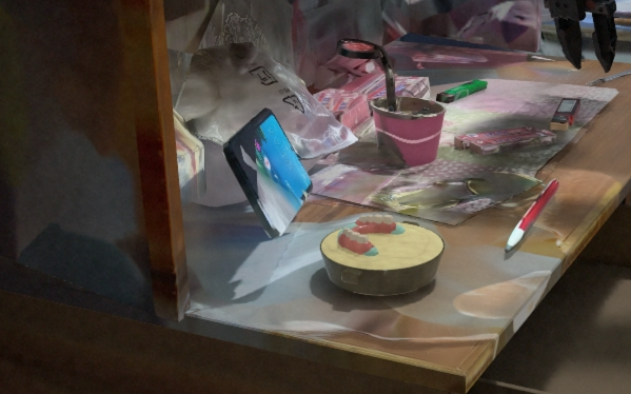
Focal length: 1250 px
closer to viewer the red pen at (519, 234) vs pixel (416, 122) = The red pen at (519, 234).
additional distance the green lighter at (449, 95) beyond the smartphone at (281, 194) = 384 millimeters.
the green lighter at (449, 95) → the round denture model at (369, 254) length = 475 millimeters.
measured depth of the round denture model at (369, 254) = 881 millimeters.
the pink tub at (421, 142) depth = 1128 millimeters.
